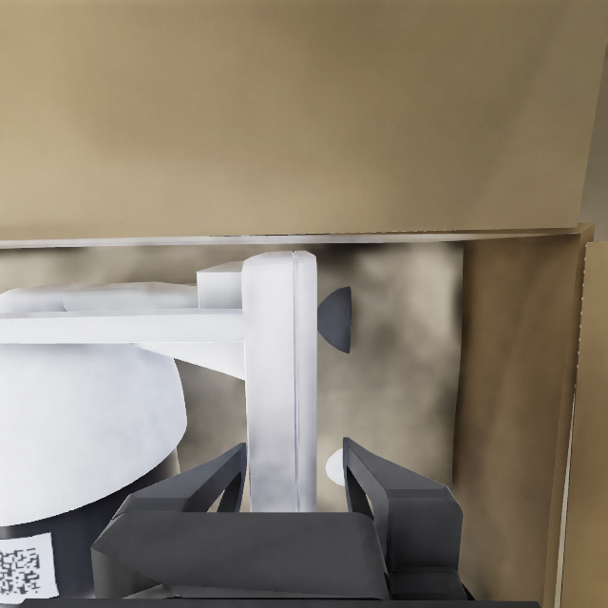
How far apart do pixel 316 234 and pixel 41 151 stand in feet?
0.368

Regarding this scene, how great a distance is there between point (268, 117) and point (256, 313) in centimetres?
7.6

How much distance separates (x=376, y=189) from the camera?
13.1cm

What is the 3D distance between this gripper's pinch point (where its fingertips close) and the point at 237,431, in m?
0.096

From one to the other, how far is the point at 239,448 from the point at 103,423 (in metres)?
0.060

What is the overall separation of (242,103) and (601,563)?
0.838 ft

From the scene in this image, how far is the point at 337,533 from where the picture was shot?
8.1 cm

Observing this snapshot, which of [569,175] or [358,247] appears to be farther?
[358,247]

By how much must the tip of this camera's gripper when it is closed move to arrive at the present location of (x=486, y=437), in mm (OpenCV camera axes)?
(123, 12, 46)

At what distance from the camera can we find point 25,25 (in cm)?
11.9

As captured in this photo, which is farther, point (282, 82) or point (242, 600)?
point (282, 82)

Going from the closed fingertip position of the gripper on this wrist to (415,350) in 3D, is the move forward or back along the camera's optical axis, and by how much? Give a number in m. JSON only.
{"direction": "forward", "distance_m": 0.073}

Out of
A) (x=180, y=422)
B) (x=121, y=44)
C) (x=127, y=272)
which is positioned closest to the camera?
(x=121, y=44)

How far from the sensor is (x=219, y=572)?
0.075 m

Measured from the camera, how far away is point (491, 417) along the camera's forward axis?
206mm

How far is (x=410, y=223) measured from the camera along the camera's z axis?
134 mm

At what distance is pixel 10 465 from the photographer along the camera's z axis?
4.96 inches

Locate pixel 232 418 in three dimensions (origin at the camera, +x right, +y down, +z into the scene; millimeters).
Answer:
(-54, 86, 245)

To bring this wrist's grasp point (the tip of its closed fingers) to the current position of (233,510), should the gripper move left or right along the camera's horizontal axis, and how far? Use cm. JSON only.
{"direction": "left", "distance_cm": 2.5}

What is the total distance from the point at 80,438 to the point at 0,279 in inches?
6.51

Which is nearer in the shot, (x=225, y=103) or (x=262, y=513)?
(x=262, y=513)

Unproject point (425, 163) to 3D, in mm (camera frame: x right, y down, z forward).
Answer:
(48, -55, 129)

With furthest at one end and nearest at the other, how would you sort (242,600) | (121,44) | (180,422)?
(180,422) > (121,44) > (242,600)

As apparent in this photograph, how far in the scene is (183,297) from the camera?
154 mm

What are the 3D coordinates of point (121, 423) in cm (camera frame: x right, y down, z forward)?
(-8.2, 5.3, 14.7)

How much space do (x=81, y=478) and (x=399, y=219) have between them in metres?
0.170

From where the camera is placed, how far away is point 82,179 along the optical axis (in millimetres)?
129
